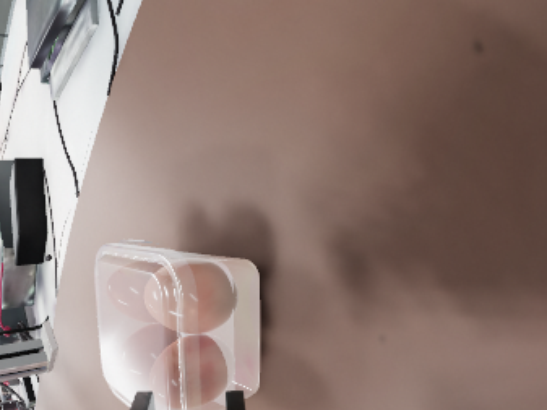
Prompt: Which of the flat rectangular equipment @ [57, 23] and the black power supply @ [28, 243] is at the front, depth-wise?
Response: flat rectangular equipment

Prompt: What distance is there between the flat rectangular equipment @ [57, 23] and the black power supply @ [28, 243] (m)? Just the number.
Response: 0.297

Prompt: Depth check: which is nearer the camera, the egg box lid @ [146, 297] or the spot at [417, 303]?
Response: spot at [417, 303]

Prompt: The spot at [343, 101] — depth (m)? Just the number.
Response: 0.180

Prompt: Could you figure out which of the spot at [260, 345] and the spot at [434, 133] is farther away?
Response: spot at [260, 345]

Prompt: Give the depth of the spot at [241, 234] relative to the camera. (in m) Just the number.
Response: 0.229

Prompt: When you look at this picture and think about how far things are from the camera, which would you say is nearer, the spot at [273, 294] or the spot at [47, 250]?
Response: spot at [273, 294]

